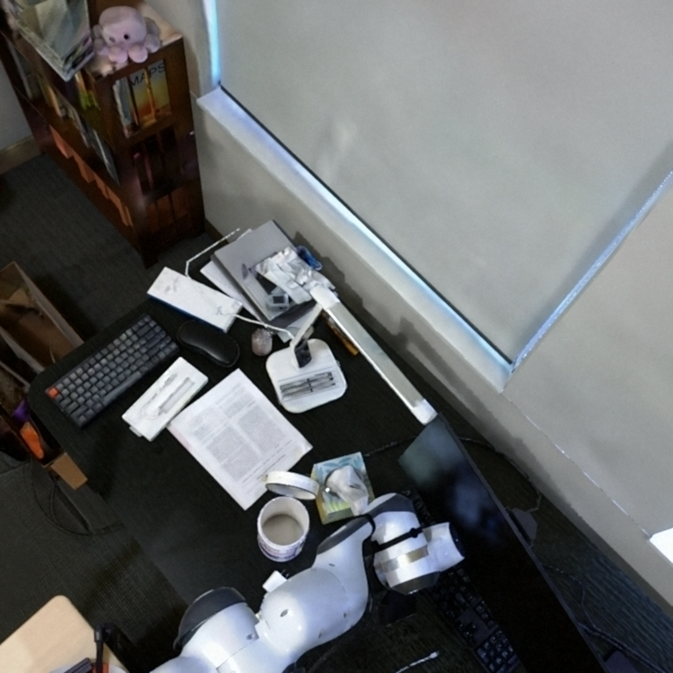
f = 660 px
How far from the camera would you say the black monitor at (563,646) is? (in m)
1.2
I'd like the distance from the camera to the flat white carton at (180,286). (in m)
1.8
Depth reading at pixel (608,10)? (in m)
1.0
depth from camera for the grey rectangular slab at (270,237)
(in m)
1.8
Say how far the black monitor at (563,646) is from the white box at (166,402). (in m)
1.0
please estimate depth for the white box at (166,402)
(in m)
1.6
From the white printed paper at (220,434), how far is the flat white carton at (180,286)? (in m)
0.4
How far is the white desk lamp at (314,350) from where the picture was taken? (in m)
1.7
